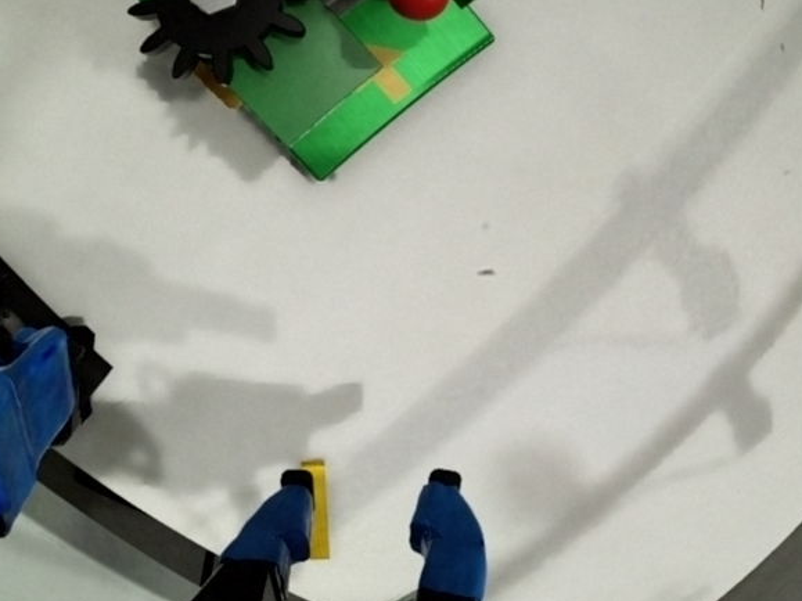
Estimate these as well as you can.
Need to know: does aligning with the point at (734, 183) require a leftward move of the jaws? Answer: nope
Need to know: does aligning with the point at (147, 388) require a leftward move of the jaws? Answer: yep
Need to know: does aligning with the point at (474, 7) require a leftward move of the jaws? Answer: nope
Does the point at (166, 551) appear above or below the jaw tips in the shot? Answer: below
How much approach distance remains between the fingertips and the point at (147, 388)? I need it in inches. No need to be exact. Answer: 3 in
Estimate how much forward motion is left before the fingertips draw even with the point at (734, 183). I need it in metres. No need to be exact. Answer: 0.11 m
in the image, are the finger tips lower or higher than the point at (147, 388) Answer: lower
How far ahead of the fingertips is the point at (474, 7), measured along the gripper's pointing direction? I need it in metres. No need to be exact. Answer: 0.09 m
